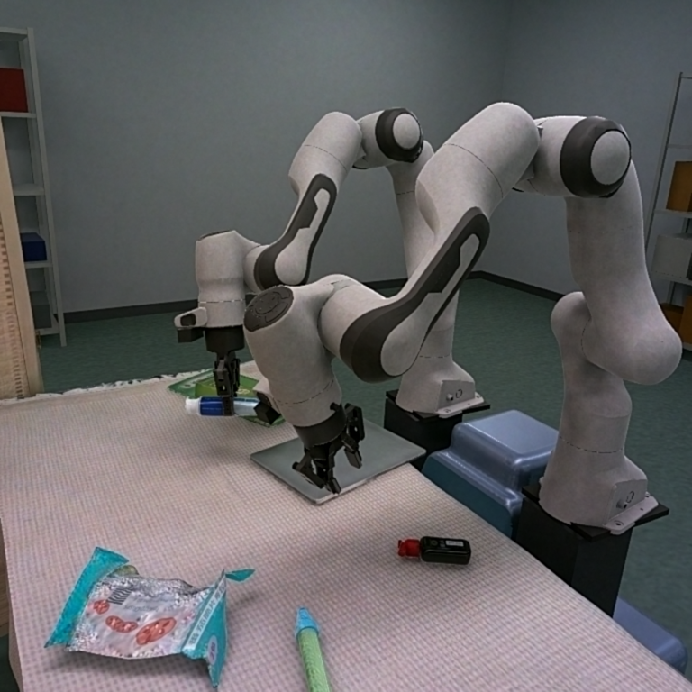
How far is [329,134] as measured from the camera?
4.072 feet

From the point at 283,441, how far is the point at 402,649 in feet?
1.969

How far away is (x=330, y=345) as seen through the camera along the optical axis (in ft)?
2.579

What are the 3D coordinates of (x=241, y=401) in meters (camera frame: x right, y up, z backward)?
(-0.203, -0.107, -1.213)

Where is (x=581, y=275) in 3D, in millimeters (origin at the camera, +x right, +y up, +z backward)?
(370, 111, -987)

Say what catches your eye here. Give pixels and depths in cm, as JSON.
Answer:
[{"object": "black bottle", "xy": [439, 545], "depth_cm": 99.4}, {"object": "toothpaste tube", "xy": [207, 405], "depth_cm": 120.9}]

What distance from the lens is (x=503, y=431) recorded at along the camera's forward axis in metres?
1.388

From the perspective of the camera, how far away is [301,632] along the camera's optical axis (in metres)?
0.814

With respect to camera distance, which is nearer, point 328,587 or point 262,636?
point 262,636

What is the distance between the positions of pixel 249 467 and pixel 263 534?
0.224m

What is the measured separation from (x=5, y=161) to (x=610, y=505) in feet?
4.608

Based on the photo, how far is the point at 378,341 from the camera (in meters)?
0.722

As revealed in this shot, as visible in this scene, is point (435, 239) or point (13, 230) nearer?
point (435, 239)

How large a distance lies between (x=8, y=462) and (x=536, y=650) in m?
1.006

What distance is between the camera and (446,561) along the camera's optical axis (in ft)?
3.224

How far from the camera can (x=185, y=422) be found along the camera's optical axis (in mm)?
1427

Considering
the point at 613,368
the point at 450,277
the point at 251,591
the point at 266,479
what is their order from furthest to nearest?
the point at 266,479 > the point at 613,368 > the point at 251,591 > the point at 450,277

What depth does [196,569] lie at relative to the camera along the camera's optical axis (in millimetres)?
957
